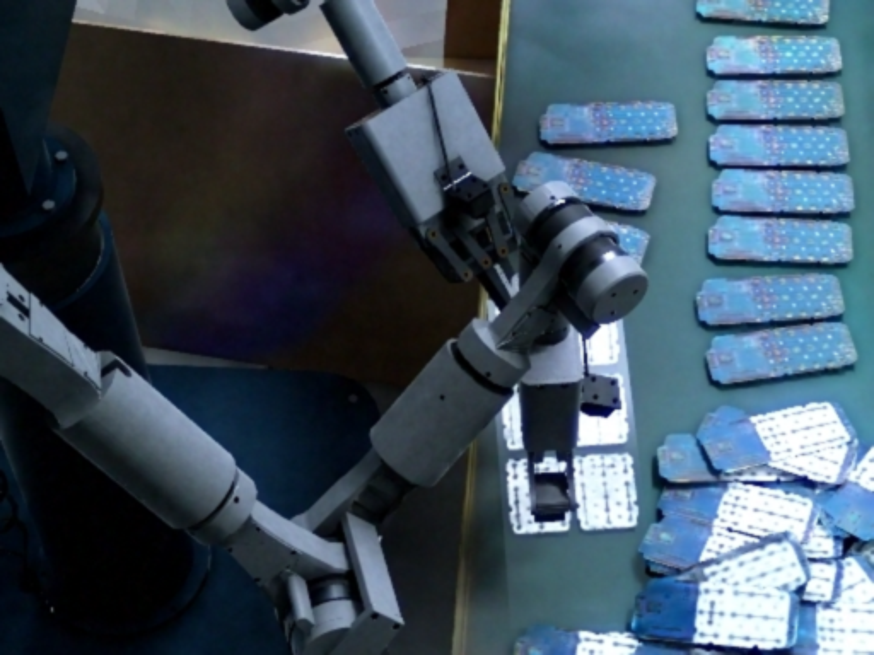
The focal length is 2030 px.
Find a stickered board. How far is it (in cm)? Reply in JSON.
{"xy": [796, 437], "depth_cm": 165.1}
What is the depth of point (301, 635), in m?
1.317
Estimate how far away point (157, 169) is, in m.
2.378
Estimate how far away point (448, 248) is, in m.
1.650
